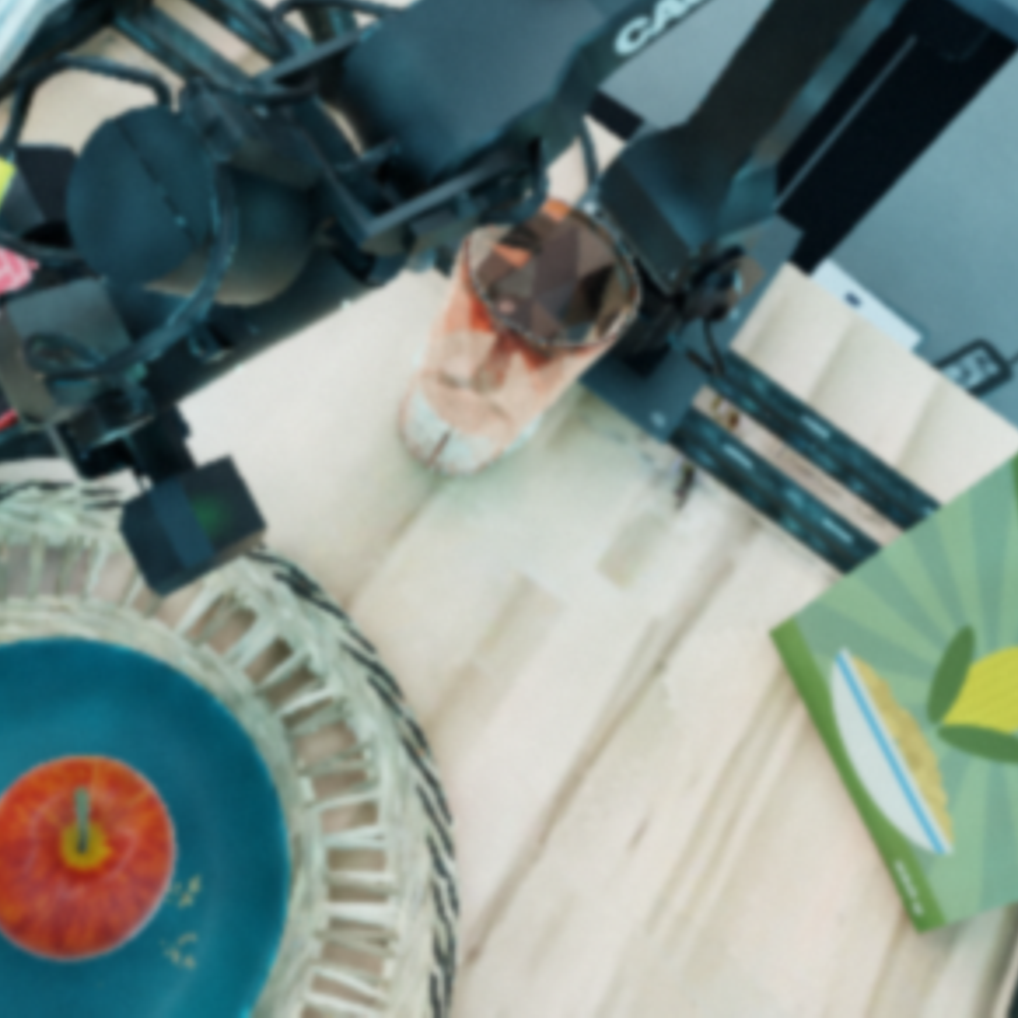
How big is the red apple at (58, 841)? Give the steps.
Actual size ≈ 7.3 cm
Edge pixels: (6, 790), (143, 926)
Apparent size = √((143 − 6)² + (926 − 790)²) = 193 px
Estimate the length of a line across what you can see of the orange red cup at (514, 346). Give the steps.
Actual size ≈ 8.1 cm
Edge pixels: (447, 279), (562, 395)
Apparent size = √((562 − 447)² + (395 − 279)²) = 163 px
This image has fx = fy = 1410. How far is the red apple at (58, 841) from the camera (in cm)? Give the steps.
Depth = focal length × actual size / apparent size = 1410 × 7.3 / 193 = 53.3 cm
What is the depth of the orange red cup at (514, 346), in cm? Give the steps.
Depth = focal length × actual size / apparent size = 1410 × 8.1 / 163 = 70.1 cm
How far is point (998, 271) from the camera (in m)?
2.22
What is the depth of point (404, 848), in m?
0.65
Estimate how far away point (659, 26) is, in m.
0.50
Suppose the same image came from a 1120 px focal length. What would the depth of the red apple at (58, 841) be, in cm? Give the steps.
Depth = focal length × actual size / apparent size = 1120 × 7.3 / 193 = 42.4 cm
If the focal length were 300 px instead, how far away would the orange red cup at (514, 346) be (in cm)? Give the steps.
Depth = focal length × actual size / apparent size = 300 × 8.1 / 163 = 14.9 cm
